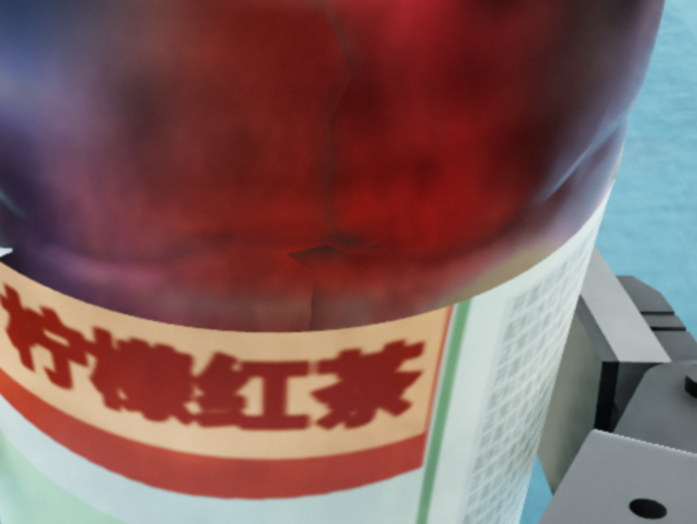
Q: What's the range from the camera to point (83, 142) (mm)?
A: approx. 84 mm
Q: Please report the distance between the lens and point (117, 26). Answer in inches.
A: approx. 3.1 in
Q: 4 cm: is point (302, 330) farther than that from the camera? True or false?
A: true
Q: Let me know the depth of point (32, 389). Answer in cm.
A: approx. 10.8 cm
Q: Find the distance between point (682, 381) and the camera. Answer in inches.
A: approx. 4.5 in
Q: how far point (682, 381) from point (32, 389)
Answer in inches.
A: approx. 2.3 in
